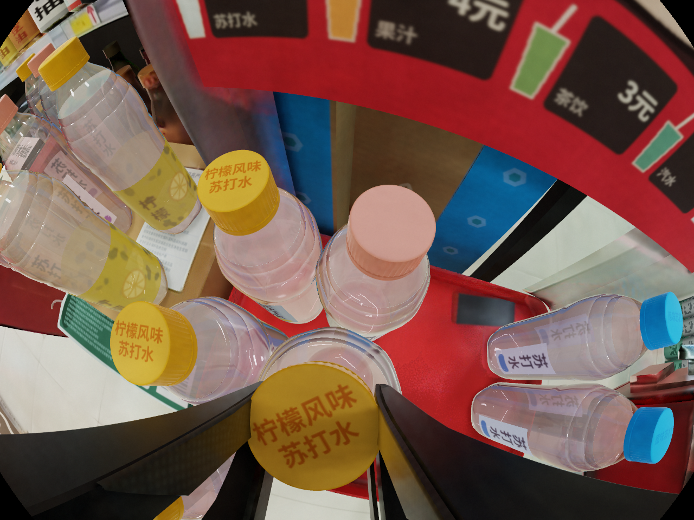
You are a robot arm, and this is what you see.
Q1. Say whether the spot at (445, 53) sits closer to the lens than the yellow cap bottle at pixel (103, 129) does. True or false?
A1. True

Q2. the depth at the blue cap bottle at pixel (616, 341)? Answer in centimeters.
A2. 11 cm

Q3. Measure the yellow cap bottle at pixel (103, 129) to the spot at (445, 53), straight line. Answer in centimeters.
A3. 18 cm

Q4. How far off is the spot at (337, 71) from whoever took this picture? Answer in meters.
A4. 0.09 m

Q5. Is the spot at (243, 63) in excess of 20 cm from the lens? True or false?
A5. False

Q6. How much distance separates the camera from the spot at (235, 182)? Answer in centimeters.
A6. 10 cm

